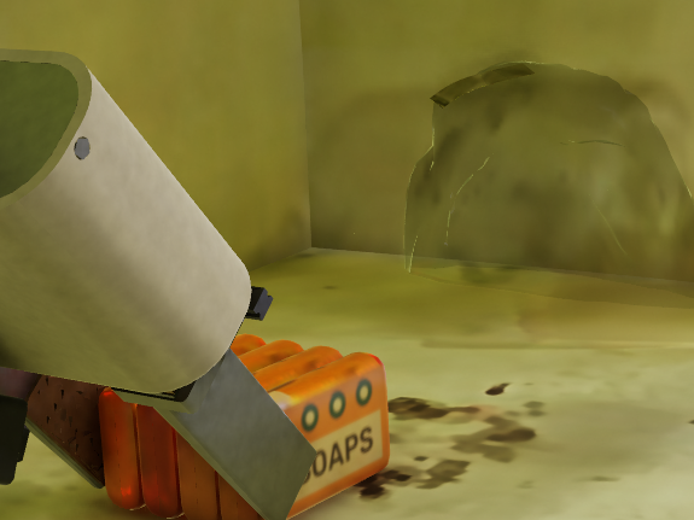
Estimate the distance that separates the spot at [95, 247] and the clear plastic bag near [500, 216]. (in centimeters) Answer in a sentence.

I get 41 cm.

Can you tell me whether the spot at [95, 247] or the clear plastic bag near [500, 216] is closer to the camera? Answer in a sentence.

That's the spot at [95, 247].

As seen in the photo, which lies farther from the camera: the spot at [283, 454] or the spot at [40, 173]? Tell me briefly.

Looks like the spot at [283, 454].

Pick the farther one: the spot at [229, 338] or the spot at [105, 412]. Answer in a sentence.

The spot at [105, 412] is the more distant one.

